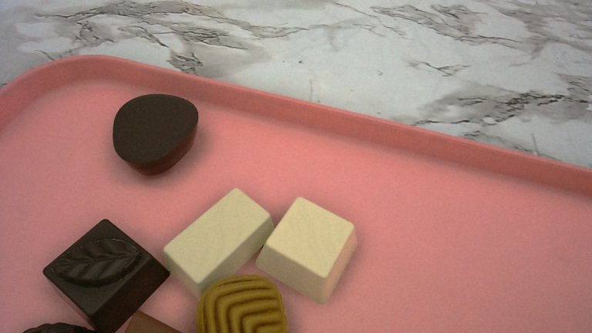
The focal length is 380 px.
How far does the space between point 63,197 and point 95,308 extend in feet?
0.192

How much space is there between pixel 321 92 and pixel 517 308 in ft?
0.416

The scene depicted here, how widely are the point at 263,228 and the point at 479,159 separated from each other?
9.7 cm

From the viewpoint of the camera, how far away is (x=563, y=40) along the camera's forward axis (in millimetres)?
239

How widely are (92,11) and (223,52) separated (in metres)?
0.090

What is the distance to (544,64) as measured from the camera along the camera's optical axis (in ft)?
0.729

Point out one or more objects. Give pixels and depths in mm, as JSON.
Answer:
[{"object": "white square chocolate", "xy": [314, 250], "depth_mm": 123}, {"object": "dark square chocolate", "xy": [86, 267], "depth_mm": 113}]

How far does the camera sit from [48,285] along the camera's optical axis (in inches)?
4.97

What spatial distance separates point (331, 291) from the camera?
12.9cm

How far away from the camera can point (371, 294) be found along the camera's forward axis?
0.428 feet

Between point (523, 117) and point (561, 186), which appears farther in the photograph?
point (523, 117)

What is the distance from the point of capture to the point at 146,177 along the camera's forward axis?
0.508 ft

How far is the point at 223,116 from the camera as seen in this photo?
0.585ft

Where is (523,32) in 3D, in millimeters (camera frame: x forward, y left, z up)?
(242, -145, 85)

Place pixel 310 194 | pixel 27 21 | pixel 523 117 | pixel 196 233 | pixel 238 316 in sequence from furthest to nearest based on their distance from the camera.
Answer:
pixel 27 21 > pixel 523 117 > pixel 310 194 > pixel 196 233 > pixel 238 316

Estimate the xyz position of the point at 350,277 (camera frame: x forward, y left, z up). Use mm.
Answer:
(134, -19, -39)

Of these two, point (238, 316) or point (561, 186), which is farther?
point (561, 186)

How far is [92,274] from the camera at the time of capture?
111mm
